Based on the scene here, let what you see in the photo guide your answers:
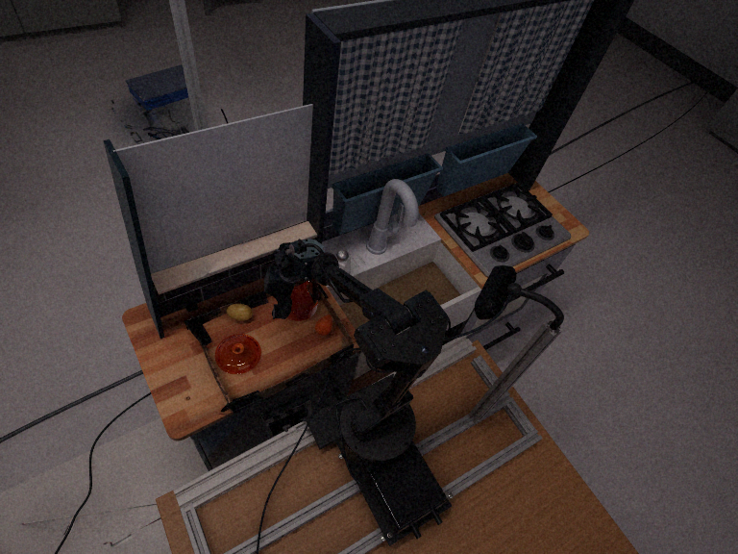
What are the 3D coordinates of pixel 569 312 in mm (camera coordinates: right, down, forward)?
(738, 129, 1781)

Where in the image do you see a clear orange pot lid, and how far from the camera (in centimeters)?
(238, 352), 90.6 centimeters

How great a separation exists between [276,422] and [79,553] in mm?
564

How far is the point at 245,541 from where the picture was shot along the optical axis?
2.402 ft

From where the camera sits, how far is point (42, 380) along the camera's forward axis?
136.6 centimetres

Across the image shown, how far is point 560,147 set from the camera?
2.373 meters

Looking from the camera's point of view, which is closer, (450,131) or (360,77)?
(360,77)

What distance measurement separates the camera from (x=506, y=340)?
1.667 m

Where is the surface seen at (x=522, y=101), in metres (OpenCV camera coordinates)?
(0.352, -0.403, 1.111)

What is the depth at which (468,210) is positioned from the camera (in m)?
1.237

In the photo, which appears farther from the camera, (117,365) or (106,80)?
(106,80)

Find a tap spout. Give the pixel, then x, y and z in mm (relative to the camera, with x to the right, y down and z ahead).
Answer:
[382,215], at (30, -131, 1036)

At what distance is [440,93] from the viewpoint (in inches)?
37.22

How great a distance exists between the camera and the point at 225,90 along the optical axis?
89.85 inches

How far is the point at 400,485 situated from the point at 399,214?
0.568 meters

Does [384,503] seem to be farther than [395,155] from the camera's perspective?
No

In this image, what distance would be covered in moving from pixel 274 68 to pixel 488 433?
2.163 m

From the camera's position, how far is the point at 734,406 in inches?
64.55

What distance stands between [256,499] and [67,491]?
73.4 cm
